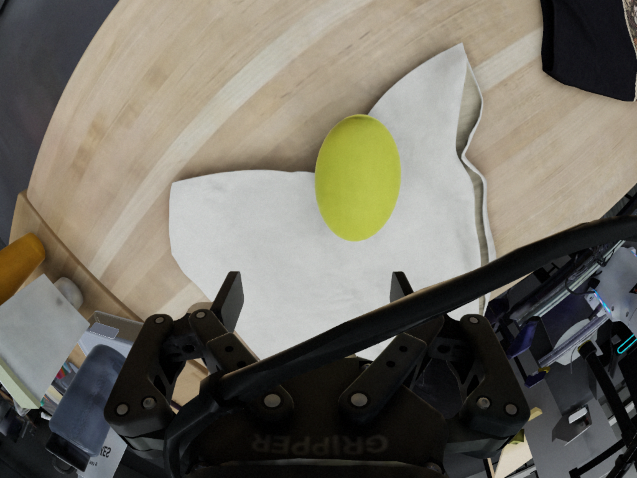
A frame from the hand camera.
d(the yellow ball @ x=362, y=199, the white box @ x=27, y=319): 17.8 inches
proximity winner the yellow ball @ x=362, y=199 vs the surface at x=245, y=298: The yellow ball @ x=362, y=199
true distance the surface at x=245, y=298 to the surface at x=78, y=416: 12.2 inches
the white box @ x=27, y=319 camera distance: 9.5 inches
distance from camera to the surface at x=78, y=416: 9.7 inches
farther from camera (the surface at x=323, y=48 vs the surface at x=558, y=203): The surface at x=558, y=203
